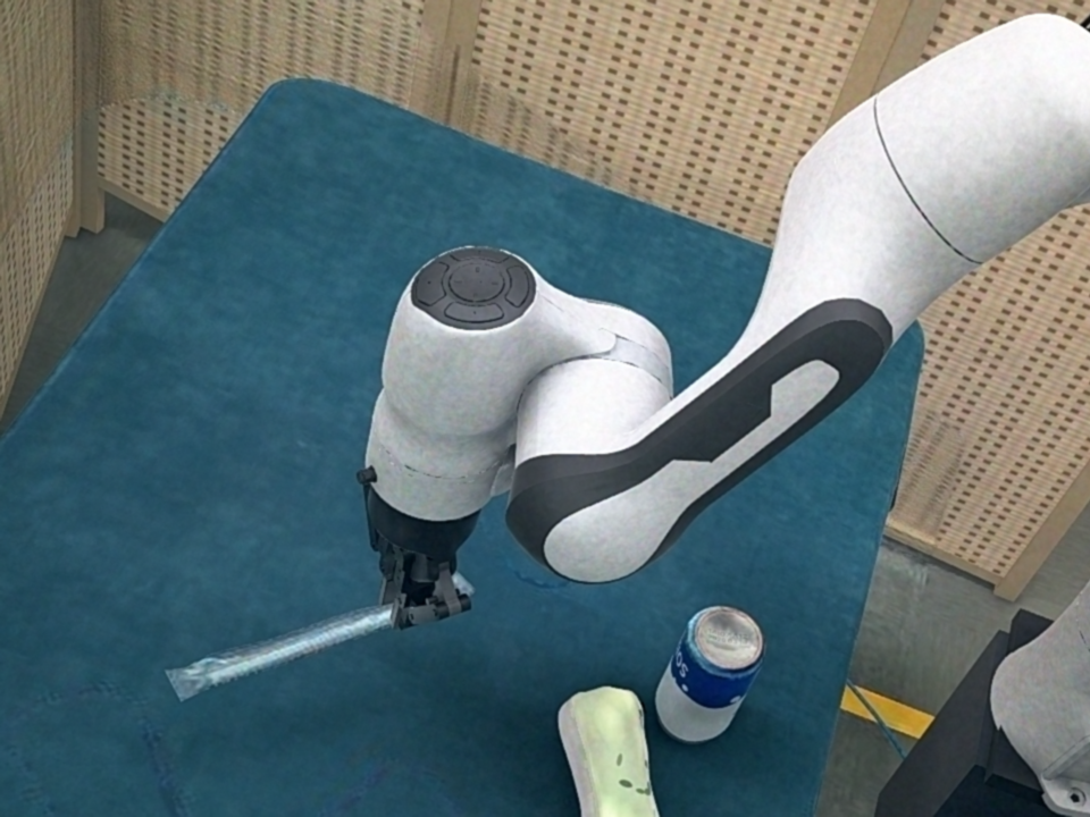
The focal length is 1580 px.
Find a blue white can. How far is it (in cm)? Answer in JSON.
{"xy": [711, 692], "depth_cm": 118.0}
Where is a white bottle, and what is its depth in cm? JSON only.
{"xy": [610, 788], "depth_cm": 114.3}
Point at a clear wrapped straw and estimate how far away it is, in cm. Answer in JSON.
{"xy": [221, 665], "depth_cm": 108.7}
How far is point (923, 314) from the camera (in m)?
2.043
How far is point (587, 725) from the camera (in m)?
1.171
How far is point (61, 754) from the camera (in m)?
1.118
